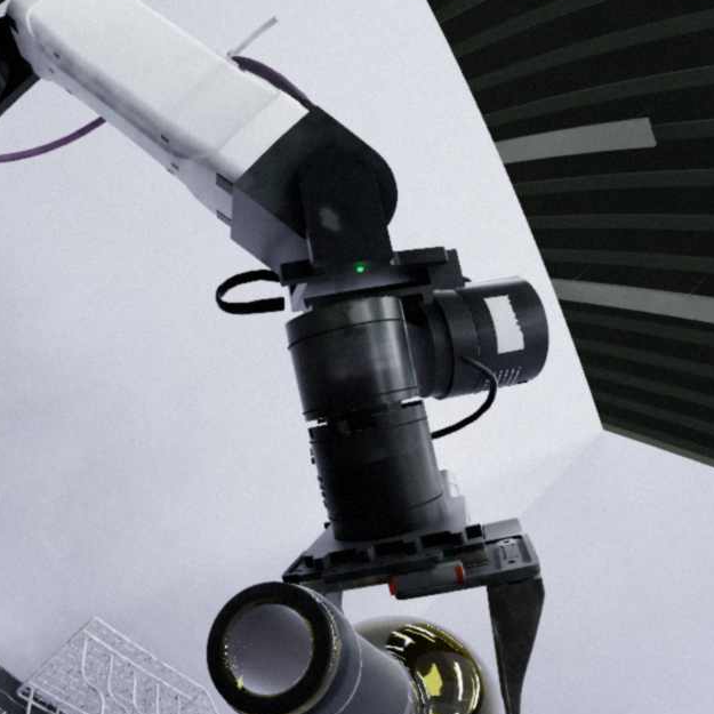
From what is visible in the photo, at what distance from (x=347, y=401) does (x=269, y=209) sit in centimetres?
8.9

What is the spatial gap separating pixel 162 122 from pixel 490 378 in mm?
198

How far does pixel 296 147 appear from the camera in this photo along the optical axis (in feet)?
0.794

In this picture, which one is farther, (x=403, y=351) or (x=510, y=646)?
(x=403, y=351)

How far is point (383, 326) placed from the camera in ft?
0.807

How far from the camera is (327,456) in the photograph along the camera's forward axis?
0.244 meters

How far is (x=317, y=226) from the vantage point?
9.16 inches

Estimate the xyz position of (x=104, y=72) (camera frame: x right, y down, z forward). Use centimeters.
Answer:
(-12.7, -14.0, 23.5)

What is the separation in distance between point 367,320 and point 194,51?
163mm

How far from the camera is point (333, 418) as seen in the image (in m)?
0.255

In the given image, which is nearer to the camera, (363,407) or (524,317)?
(363,407)

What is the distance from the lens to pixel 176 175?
0.270m

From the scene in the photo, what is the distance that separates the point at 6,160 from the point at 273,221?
0.300m

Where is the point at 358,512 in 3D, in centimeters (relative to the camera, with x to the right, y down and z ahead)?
(0.0, 6.7, 23.6)

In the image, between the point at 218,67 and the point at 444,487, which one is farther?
the point at 444,487

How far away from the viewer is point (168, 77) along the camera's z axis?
24.1 cm

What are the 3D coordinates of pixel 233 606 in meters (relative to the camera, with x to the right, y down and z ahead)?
(-0.026, 0.049, 0.104)

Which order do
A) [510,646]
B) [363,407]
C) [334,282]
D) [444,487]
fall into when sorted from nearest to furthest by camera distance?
[510,646] < [363,407] < [334,282] < [444,487]

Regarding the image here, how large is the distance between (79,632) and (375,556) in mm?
462

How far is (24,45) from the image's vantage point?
0.803 feet

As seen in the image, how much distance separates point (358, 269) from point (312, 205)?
0.034 meters

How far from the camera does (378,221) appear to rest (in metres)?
0.239

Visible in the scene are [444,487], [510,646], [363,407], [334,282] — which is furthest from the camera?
[444,487]
